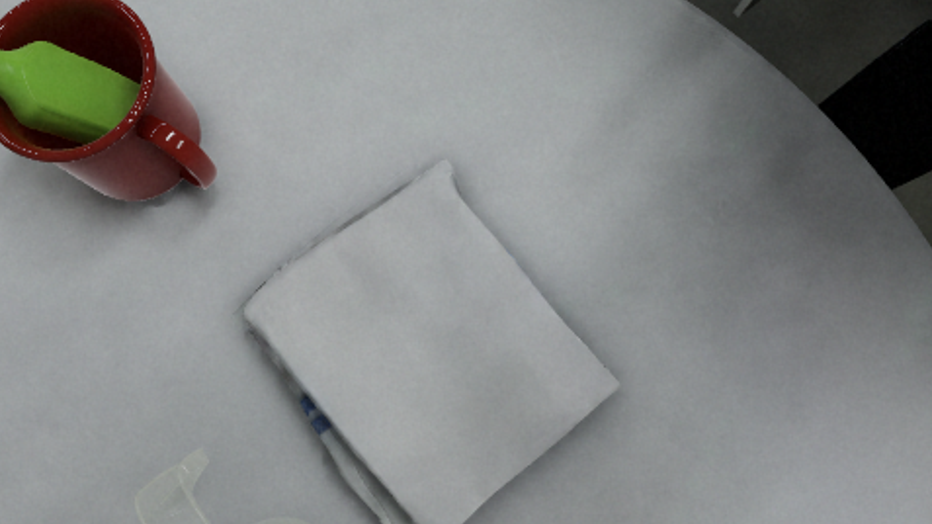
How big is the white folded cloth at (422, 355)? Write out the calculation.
Actual size ≈ 17.2 cm
Edges: (325, 229), (515, 475)
Size in the image = √((515 - 325)² + (475 - 229)²) = 311 px
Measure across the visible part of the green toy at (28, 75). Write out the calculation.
Actual size ≈ 3.8 cm
Edges: (13, 113), (43, 41)
Size in the image = √((43 - 13)² + (113 - 41)²) = 78 px
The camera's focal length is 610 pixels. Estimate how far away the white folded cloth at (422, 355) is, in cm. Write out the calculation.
Depth = focal length · actual size / size in the image = 610 · 17.2 / 311 = 33.7 cm
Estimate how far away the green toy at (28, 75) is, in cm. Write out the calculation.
Depth = focal length · actual size / size in the image = 610 · 3.8 / 78 = 29.7 cm
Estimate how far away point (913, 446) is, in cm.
32.7
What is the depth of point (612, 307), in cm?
34.7
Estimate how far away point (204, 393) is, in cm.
35.3
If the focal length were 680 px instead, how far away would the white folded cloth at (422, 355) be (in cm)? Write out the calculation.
Depth = focal length · actual size / size in the image = 680 · 17.2 / 311 = 37.6 cm
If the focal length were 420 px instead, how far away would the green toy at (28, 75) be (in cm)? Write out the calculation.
Depth = focal length · actual size / size in the image = 420 · 3.8 / 78 = 20.5 cm
